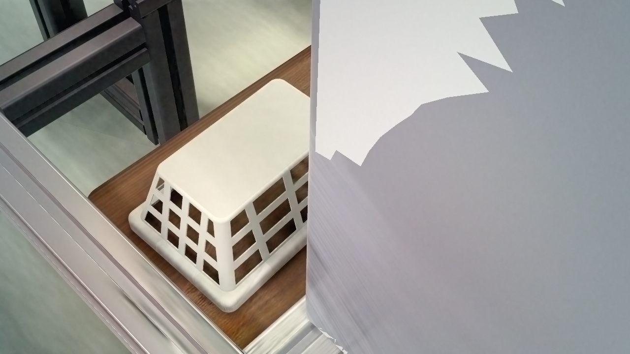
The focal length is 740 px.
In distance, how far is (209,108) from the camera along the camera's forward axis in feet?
2.407

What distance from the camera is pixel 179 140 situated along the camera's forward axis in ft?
1.777

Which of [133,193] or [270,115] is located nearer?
[270,115]

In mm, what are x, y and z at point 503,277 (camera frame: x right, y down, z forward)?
(62, 33, 243)

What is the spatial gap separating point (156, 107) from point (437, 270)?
0.423 metres

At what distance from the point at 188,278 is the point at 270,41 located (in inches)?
15.28

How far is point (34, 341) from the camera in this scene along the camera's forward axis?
22.96 inches

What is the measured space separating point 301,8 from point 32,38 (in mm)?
293

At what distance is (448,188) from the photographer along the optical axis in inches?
9.32

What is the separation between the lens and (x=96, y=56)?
544 mm

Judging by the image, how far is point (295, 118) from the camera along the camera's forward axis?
0.472 meters

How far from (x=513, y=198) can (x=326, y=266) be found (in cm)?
14.9

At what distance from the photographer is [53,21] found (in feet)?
2.364

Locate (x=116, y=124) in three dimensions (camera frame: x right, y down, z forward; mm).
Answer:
(-194, -52, 719)

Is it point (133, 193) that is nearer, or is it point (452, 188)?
point (452, 188)

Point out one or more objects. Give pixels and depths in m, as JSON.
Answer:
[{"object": "white basket", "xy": [258, 149], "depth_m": 0.456}]

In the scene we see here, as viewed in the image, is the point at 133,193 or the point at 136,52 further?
the point at 136,52

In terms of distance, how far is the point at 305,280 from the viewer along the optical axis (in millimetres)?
475
